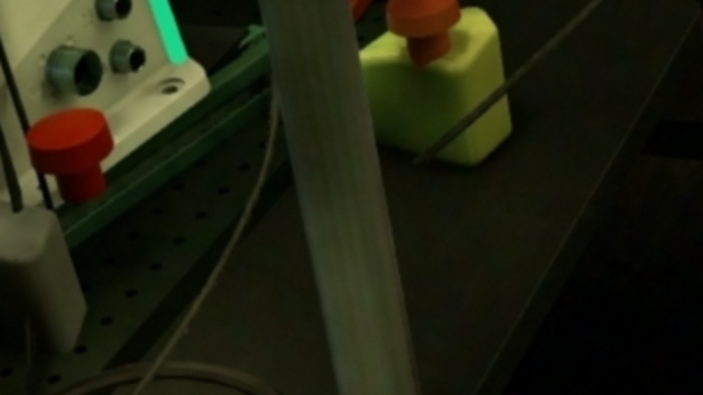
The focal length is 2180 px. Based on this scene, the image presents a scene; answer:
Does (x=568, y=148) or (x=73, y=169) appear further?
(x=568, y=148)

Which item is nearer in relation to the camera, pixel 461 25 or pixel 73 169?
pixel 73 169

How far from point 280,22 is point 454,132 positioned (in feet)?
0.332

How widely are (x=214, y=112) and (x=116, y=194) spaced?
0.083m

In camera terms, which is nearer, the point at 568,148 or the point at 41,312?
the point at 41,312

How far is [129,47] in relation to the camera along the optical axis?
1085 millimetres

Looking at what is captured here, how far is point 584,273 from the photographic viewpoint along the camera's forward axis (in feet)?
8.456

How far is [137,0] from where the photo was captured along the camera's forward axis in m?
1.097

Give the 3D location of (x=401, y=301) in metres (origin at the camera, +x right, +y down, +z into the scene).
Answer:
(0.020, 0.041, 0.856)

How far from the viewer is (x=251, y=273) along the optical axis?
1046 millimetres

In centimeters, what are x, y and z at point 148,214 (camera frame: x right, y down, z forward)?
(-10.1, 0.8, 108.6)

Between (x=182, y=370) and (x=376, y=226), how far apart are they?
0.385ft

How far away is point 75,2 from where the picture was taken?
3.476 feet

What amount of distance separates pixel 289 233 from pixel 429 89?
10.0cm

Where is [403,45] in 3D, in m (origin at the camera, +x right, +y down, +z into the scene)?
(0.026, -0.076, 1.088)

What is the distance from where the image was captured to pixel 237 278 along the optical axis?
1.044m

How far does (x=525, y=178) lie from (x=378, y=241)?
255 millimetres

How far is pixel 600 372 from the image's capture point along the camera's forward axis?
2407mm

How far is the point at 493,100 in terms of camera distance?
2.801 ft

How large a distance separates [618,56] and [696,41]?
0.052 metres

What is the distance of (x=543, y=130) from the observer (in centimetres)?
111.4
